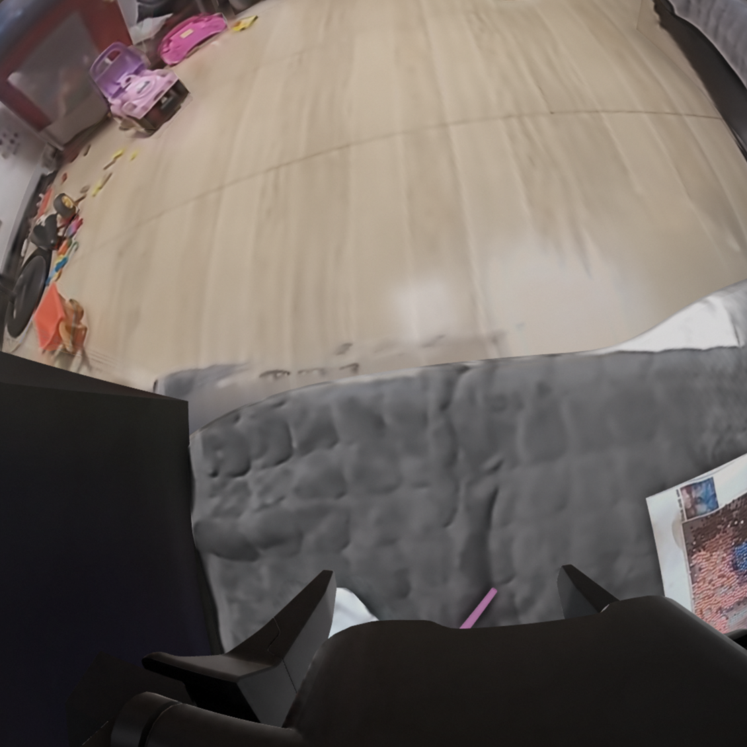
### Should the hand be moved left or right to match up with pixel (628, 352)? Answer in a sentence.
It's right for pixel (628, 352).

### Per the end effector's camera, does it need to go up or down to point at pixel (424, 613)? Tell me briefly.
Direction: down.

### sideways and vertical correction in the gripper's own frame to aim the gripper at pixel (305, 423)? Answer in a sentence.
In the tool frame, pointing the fingers straight at pixel (305, 423) calls for a shift of 0.112 meters to the left and 0.017 meters down.

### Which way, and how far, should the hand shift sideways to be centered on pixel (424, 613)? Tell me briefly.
Should be 0.007 meters to the left.

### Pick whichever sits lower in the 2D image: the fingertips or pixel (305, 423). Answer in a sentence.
The fingertips are lower in the 2D image.

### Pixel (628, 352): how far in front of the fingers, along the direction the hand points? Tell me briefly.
Roughly 0.203 meters ahead of the tips.

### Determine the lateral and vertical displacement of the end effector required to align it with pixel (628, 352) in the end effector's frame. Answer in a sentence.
Go 0.175 meters to the right and 0.049 meters up.

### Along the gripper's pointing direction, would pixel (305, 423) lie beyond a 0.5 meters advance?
no

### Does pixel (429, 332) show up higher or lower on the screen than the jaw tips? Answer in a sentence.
Pixel (429, 332) is higher in the picture.

